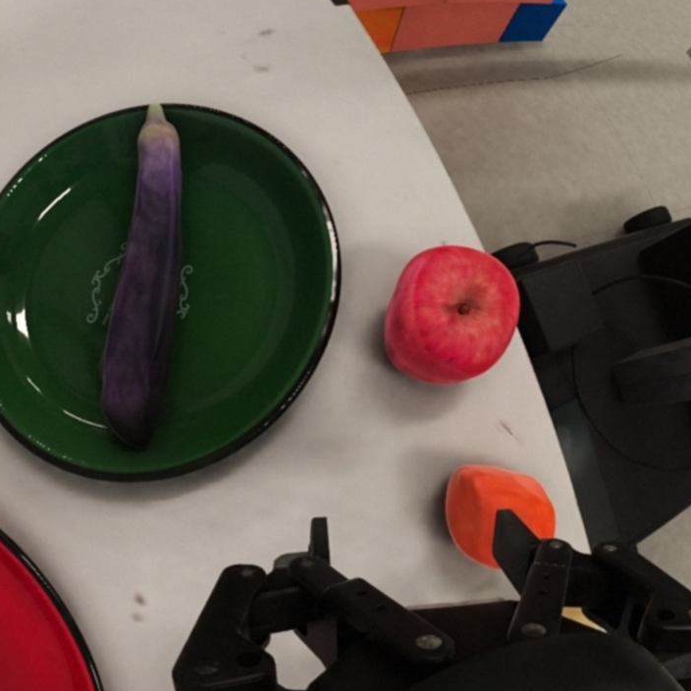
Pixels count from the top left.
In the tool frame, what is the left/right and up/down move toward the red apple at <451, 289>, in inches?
1.0 in right, 4.0 in up
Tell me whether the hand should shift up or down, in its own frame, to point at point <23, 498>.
down
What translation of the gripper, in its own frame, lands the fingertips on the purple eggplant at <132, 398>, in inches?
5.2 in left, 1.9 in up, 1.7 in forward
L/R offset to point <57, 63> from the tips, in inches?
9.5 in left
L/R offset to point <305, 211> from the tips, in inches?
1.8 in left
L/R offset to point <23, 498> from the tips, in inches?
8.6 in left
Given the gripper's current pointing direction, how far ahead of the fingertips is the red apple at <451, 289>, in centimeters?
4.3 cm
